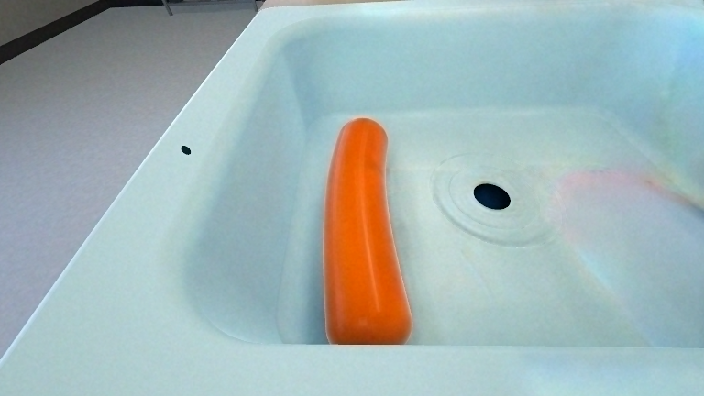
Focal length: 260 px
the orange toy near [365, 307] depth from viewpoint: 7.2 cm
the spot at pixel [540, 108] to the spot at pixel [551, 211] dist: 9.1 cm
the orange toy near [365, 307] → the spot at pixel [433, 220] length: 6.6 cm
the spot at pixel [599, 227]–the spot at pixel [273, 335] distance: 14.7 cm
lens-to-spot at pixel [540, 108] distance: 17.7 cm
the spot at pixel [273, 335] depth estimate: 8.4 cm
